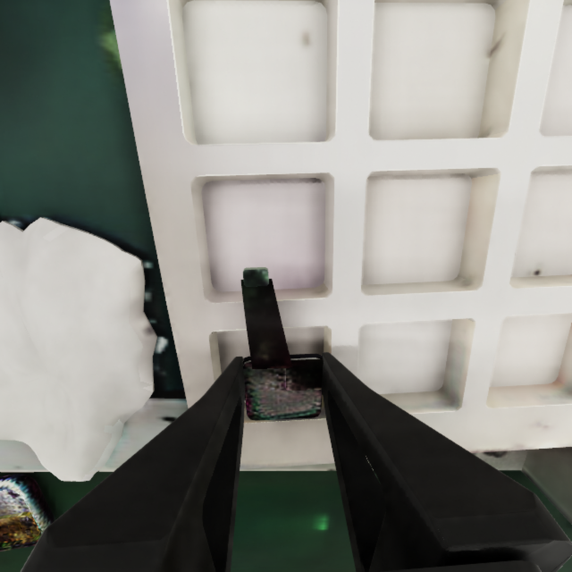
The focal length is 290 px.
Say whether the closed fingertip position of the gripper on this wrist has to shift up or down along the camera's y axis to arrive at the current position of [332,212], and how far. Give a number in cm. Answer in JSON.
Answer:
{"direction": "up", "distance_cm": 6.1}

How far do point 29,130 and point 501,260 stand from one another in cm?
19.9

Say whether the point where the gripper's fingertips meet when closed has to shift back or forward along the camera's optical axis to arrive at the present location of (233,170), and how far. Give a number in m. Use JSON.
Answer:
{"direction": "back", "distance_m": 0.017}

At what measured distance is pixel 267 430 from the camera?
135mm

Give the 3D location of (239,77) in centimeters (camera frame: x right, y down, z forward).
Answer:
(-1.7, -7.6, 10.4)

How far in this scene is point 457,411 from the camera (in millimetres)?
138

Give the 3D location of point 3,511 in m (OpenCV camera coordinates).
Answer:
(-0.161, 0.128, 0.163)

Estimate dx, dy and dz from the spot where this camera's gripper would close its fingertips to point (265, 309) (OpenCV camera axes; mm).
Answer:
(-5, -25, -22)

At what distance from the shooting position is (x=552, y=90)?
115mm

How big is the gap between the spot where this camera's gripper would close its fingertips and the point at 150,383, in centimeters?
7.5

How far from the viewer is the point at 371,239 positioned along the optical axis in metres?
0.126

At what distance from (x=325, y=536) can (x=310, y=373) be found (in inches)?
6.14

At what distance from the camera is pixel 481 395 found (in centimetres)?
13.6

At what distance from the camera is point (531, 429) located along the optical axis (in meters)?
0.143

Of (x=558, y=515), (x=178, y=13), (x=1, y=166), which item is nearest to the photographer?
(x=178, y=13)

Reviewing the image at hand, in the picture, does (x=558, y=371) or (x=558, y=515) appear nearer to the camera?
(x=558, y=371)

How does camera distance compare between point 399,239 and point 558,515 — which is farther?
point 558,515

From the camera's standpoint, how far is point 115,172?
0.121 meters

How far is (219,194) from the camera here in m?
0.116

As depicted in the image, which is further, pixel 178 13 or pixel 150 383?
pixel 150 383

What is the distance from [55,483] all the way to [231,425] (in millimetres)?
151

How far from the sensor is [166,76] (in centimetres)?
9.1

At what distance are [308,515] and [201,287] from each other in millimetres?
173

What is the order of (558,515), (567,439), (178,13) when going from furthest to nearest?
(558,515), (567,439), (178,13)

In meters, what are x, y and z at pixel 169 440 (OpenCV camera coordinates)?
(-0.025, 0.033, 0.061)

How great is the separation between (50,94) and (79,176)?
0.031 meters

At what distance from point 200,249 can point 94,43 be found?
0.088 meters
